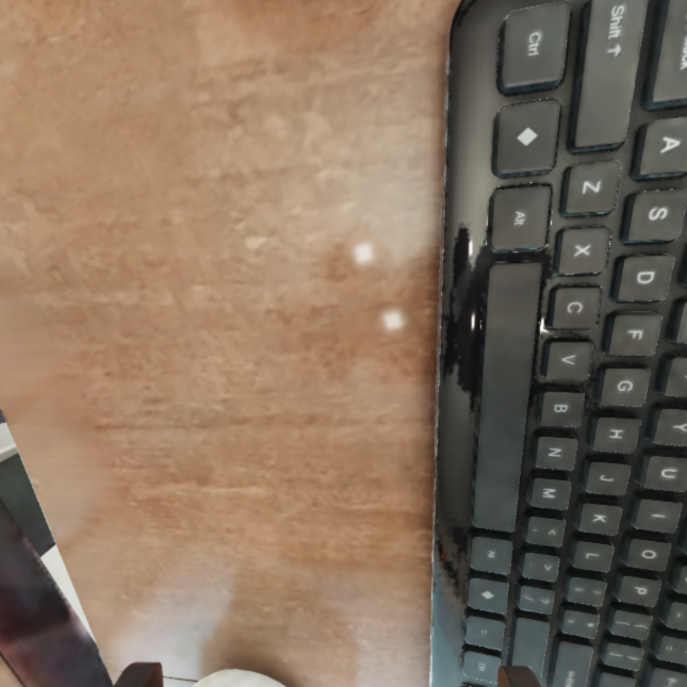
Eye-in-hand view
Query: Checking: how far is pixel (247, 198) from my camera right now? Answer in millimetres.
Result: 154mm.
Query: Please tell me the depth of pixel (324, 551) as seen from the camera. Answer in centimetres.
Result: 19.5cm.
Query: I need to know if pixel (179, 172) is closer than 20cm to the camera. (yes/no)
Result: Yes.
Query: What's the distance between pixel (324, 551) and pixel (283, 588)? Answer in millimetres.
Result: 41mm.
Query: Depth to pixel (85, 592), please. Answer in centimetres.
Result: 24.1cm.
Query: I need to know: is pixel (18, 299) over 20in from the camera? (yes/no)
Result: No.
